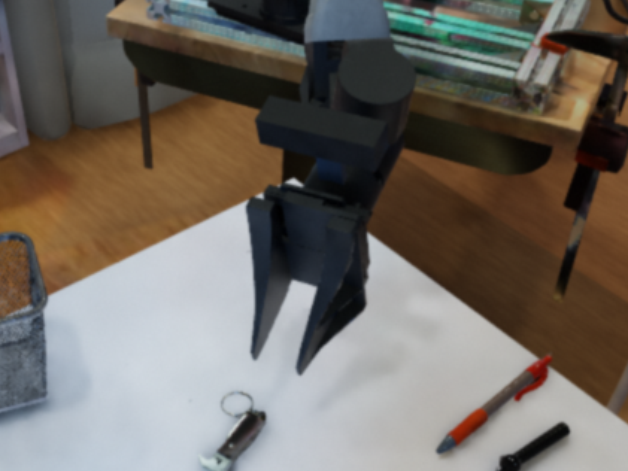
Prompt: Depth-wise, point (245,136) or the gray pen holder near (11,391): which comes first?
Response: the gray pen holder near (11,391)

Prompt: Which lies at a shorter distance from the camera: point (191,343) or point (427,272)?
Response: point (191,343)

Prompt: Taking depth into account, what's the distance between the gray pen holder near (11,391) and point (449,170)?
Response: about 5.3 ft

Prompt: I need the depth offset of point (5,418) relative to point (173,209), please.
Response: about -4.5 ft

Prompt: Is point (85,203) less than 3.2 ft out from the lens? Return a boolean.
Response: false

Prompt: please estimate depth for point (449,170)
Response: about 7.5 ft

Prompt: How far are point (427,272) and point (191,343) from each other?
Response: about 4.0 ft

